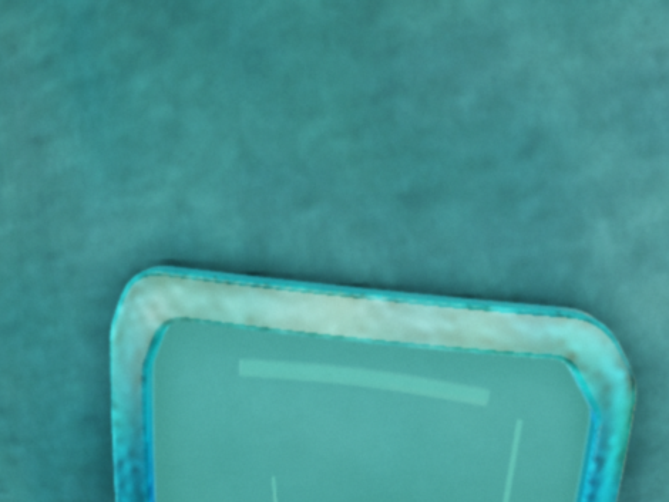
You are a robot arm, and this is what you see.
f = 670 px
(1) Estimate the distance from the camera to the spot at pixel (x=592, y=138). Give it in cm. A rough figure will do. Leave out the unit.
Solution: 13
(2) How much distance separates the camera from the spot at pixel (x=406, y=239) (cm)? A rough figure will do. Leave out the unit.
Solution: 14
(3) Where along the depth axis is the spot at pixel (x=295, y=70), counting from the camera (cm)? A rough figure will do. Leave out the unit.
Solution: 14
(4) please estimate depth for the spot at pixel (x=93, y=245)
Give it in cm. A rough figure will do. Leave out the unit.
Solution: 14
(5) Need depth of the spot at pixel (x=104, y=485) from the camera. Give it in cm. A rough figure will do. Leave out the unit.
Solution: 15
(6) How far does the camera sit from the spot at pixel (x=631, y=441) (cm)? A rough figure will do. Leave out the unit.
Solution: 14
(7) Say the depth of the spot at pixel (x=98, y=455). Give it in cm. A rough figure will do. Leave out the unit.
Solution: 15
